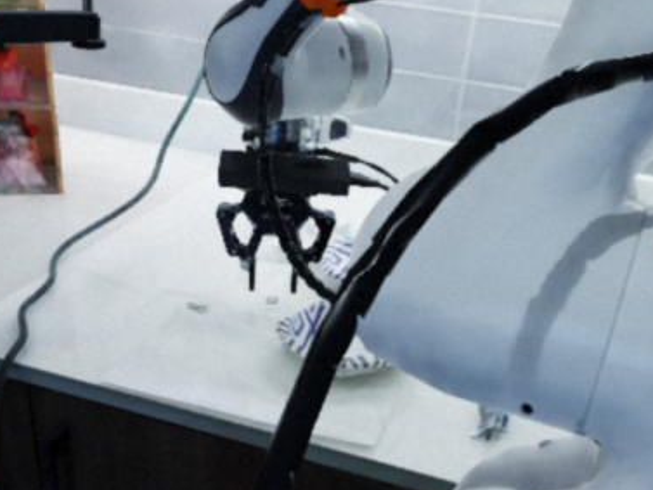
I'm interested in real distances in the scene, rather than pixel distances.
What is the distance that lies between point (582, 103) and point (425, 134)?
1.039 m

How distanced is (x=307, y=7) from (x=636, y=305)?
0.402 m

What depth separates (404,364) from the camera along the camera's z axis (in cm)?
35.5

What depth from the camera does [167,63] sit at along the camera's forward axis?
146.1 centimetres

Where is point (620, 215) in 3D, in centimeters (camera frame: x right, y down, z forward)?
(12.2, -1.1, 31.9)

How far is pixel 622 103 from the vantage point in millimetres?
308

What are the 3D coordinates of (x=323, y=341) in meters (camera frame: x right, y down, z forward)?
(-0.001, 0.027, 0.211)

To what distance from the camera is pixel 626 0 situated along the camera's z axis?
318 millimetres

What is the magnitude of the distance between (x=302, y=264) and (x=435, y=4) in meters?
0.740

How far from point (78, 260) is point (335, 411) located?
1.485 feet

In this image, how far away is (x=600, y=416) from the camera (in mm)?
313

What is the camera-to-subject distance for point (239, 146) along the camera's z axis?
1.455 metres

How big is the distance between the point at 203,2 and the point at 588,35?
116.3 cm

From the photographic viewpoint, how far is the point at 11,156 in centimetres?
121.7

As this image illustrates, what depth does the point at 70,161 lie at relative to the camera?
1.368 metres

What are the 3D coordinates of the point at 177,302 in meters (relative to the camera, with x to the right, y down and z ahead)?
(-0.180, 0.071, 0.923)

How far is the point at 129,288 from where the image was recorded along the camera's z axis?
946mm
